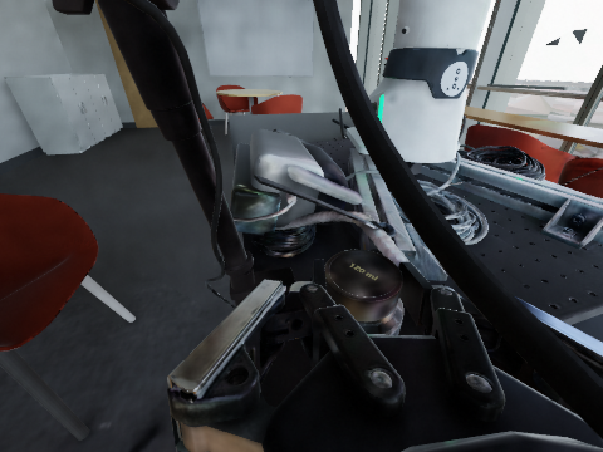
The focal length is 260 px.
In this photo, does the spot at pixel [327, 396] lie less than 10 cm from the point the shot was taken from? Yes or no?
=> yes
So how far is the spot at pixel [153, 75] from the spot at pixel [35, 350]? [cm] Digits only.
=> 159.4
The spot at pixel [334, 275] — depth? [cm] Digits only.
=> 15.4
Estimate the camera's range to the spot at pixel [333, 240]. [cm] Digits only.
=> 32.8
Tell me how far into the scene the spot at pixel [153, 75] sits, measured from the camera. [cm] Digits only.
=> 13.6
Estimate the distance that separates the spot at pixel [327, 396] and the spot at pixel [334, 275]. [cm] Digits only.
=> 8.8
